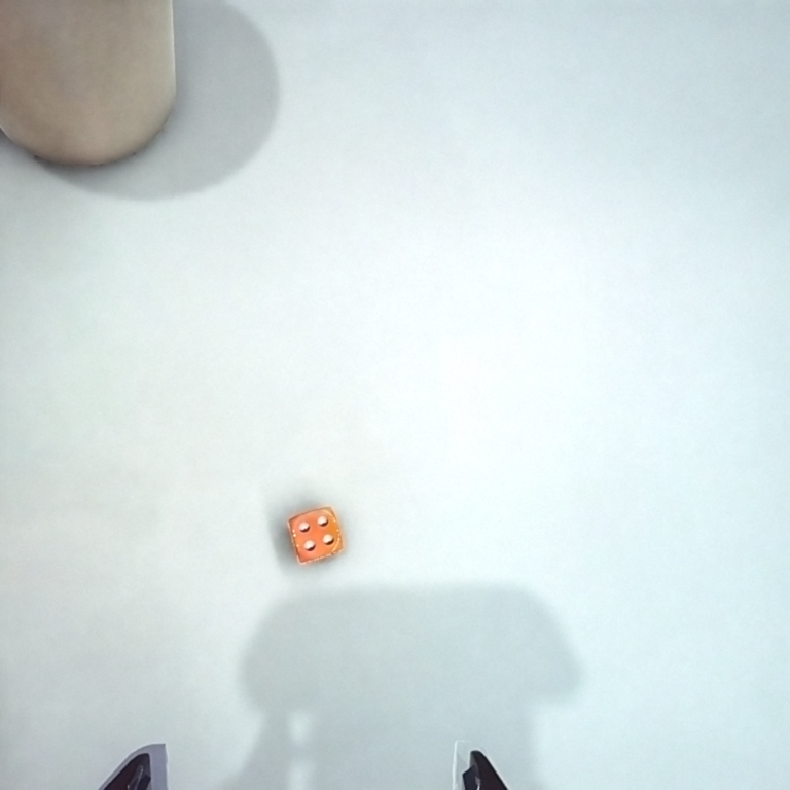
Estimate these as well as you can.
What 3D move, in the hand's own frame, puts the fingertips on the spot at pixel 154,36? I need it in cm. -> 4.5cm to the left, 10.4cm up and 12.4cm forward, relative to the hand.
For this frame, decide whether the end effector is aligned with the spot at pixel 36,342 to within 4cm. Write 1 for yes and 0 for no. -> 0
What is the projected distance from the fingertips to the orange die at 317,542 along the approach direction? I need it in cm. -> Looks like 7.7cm.
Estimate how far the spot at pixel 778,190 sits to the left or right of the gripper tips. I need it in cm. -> 14.8cm to the right, roughly.
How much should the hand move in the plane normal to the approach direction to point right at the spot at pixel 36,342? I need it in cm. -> In the tool frame, pointing the fingers straight at the spot at pixel 36,342 calls for a shift of 8.2cm to the left and 2.9cm up.
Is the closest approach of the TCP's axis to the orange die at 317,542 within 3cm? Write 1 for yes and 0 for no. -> 1
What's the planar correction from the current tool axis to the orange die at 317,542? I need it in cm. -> To center the orange die at 317,542 on the tool axis, the gripper moves 0.6cm to the left and 1.3cm down.
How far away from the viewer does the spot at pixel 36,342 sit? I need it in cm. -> Somewhere near 19.3cm.
